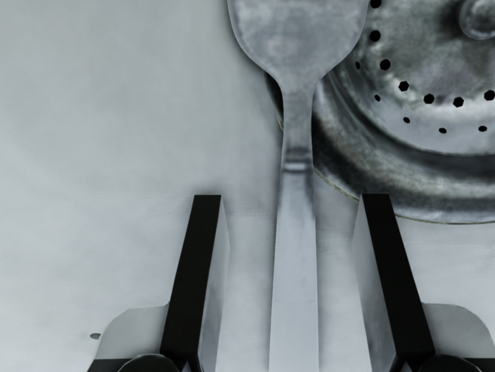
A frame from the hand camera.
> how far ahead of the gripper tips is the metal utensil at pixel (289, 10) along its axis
0.5 in
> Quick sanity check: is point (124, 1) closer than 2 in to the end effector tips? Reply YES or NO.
NO
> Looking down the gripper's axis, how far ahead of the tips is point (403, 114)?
1.4 in
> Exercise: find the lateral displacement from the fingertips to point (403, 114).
right by 1.4 in
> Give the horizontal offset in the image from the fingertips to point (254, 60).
left by 0.3 in
